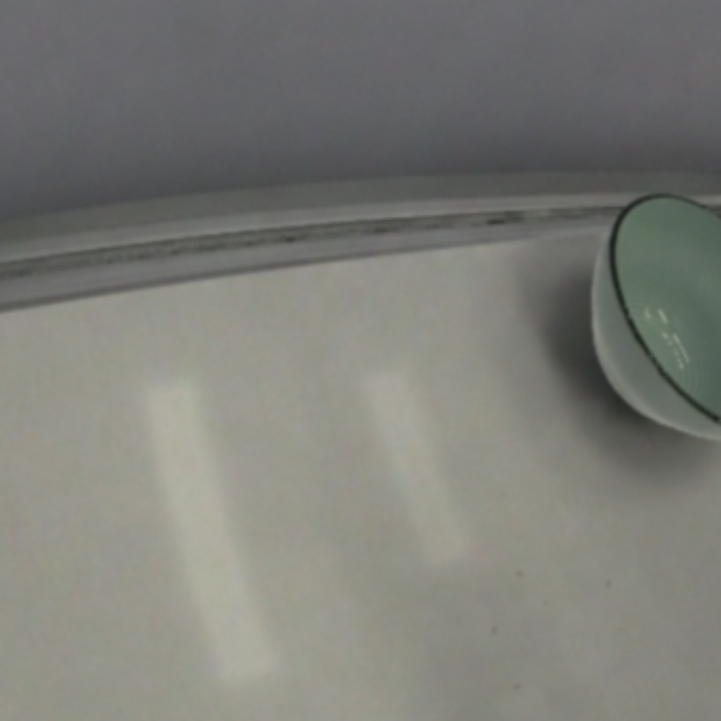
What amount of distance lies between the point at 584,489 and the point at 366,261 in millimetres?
129

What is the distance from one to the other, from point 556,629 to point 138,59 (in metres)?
0.255

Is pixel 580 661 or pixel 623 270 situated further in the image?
pixel 623 270

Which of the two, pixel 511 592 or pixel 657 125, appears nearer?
pixel 511 592

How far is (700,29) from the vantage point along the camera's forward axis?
238 millimetres

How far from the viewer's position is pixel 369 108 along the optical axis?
0.819 feet

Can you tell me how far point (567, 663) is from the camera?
190 millimetres

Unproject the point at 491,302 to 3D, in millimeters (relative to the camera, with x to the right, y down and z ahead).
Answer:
(56, -25, 252)

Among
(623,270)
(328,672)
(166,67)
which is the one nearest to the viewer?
(328,672)

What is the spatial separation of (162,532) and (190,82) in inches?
6.32

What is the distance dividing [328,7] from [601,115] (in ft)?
0.595

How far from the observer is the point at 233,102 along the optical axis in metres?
0.224

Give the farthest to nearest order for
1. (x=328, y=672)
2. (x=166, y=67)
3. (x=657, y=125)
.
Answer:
(x=657, y=125), (x=166, y=67), (x=328, y=672)

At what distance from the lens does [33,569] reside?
6.51 inches

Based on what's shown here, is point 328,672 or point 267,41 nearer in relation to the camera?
point 328,672

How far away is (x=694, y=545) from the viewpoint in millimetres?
222

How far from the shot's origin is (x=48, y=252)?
0.756 ft

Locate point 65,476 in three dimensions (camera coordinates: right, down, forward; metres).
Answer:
(-0.099, 0.039, 0.181)

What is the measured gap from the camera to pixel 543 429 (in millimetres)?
231

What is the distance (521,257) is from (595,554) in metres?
0.138

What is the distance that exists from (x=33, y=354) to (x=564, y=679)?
22.1 centimetres

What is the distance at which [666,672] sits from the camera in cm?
19.4

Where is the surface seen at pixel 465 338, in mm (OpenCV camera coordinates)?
(43, -9, 240)
